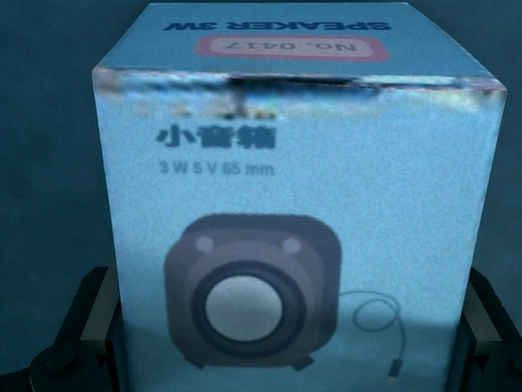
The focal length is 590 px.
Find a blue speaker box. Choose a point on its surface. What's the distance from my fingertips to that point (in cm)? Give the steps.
Where the fingertips would meet: at (282, 272), depth: about 15.7 cm
Blue speaker box: at (305, 223), depth: about 11.3 cm
Ahead = object depth - fingertip depth = 11.3 - 15.7 = -4.4 cm
Right of the fingertips: about 0.3 cm
Down from the fingertips: about -1.5 cm
Straight-line distance = sqrt(ahead^2 + right^2 + down^2) = sqrt((-4.4)^2 + 0.3^2 + (-1.5)^2) = 4.7 cm
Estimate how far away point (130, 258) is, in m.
0.117
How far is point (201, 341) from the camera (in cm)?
12.6
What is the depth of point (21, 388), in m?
0.112
